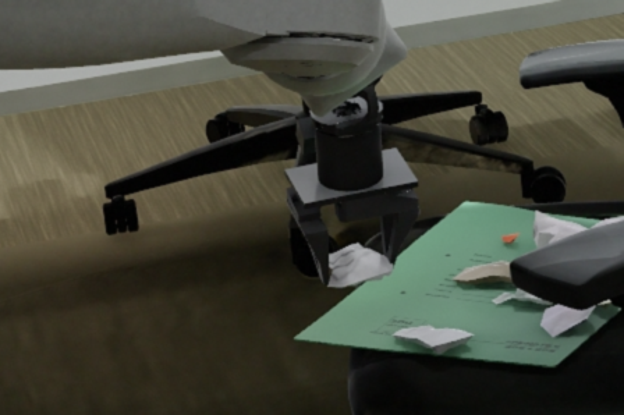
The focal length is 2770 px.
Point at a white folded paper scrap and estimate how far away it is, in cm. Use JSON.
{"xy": [438, 341], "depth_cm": 242.6}
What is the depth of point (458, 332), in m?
2.44
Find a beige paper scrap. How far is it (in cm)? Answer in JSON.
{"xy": [492, 273], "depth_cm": 256.9}
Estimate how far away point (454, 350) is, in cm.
243.8
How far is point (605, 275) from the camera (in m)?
2.16
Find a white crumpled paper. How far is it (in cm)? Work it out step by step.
Pixel: (355, 258)
Edge pixels: (333, 269), (386, 257)
Span in pixels = sqrt((386 - 333)^2 + (269 - 257)^2) = 54 px
Real span ≈ 4.8 cm
Distance from the camera = focal length * real span / span in pixels = 2770 * 4.8 / 54 = 246.2 cm
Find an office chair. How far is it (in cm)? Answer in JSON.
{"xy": [261, 139], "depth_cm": 439.9}
